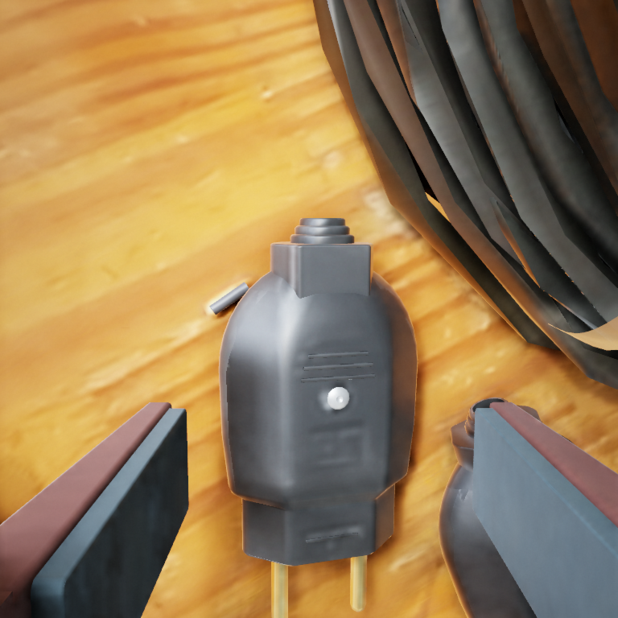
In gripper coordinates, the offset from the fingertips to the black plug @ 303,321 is 5 millimeters to the left, 24 millimeters up and 8 millimeters forward.
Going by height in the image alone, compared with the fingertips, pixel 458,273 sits higher.
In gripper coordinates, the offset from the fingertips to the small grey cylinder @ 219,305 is 24 millimeters to the left, 25 millimeters up and 23 millimeters forward.
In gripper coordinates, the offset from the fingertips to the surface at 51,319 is 59 millimeters to the left, 23 millimeters up and 16 millimeters forward.
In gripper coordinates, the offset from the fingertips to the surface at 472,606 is 36 millimeters to the right, 49 millimeters down and 29 millimeters forward.
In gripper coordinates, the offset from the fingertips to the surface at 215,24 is 24 millimeters to the left, 86 millimeters up and 26 millimeters forward.
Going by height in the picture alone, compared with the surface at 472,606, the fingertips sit higher.
